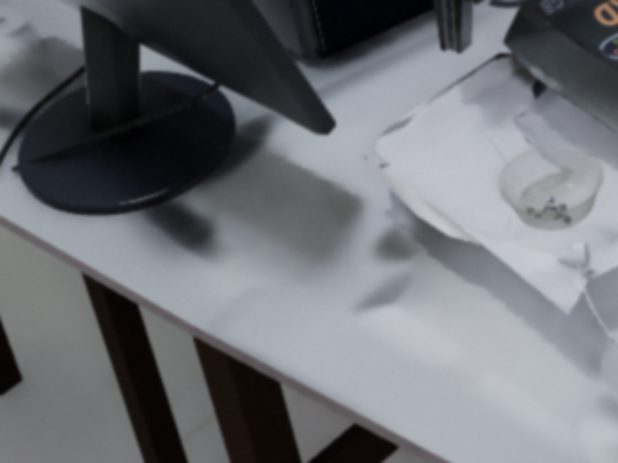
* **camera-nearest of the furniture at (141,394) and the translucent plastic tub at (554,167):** translucent plastic tub
